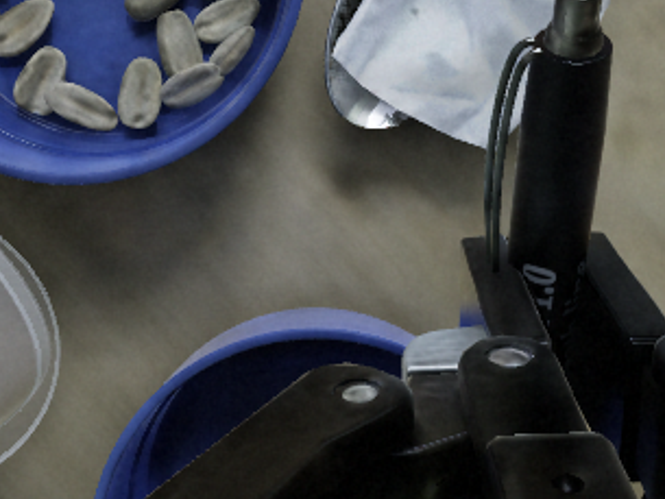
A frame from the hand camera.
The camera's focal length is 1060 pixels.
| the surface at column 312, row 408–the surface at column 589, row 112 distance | 0.05 m |
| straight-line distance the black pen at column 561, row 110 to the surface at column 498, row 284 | 0.03 m |
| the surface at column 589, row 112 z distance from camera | 0.13 m |
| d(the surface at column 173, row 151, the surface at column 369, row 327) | 0.06 m |
